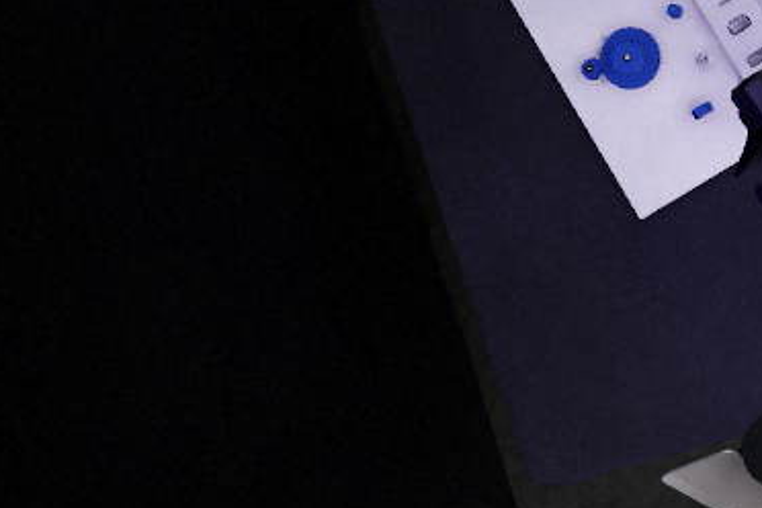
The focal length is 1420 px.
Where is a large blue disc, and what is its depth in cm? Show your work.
Pixel: (619, 68)
Opposite edges: (600, 48), (659, 67)
Apparent size = sqrt((659 - 600)^2 + (67 - 48)^2) = 62 px
Actual size: about 6.3 cm
Distance from the camera = focal length * actual size / apparent size = 1420 * 6.3 / 62 = 144.3 cm
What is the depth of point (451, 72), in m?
1.488
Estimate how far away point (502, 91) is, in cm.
147.2
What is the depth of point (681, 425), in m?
1.417
